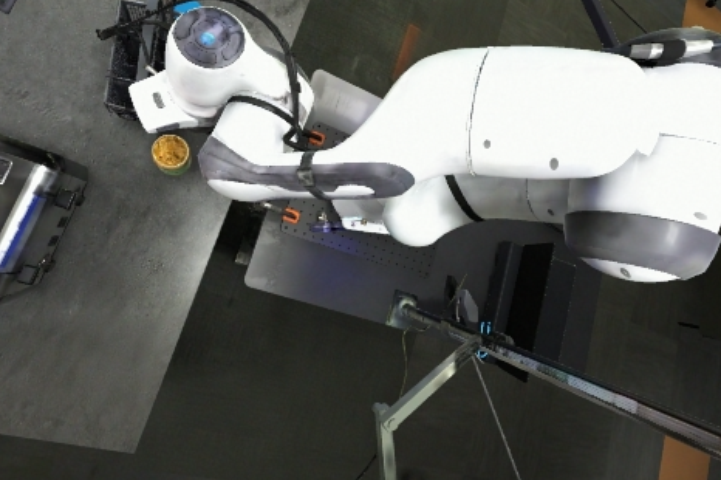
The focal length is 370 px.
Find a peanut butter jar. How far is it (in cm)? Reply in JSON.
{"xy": [175, 155], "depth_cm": 75.8}
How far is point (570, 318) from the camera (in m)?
1.241
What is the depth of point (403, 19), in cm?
223.4
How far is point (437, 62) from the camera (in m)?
0.310
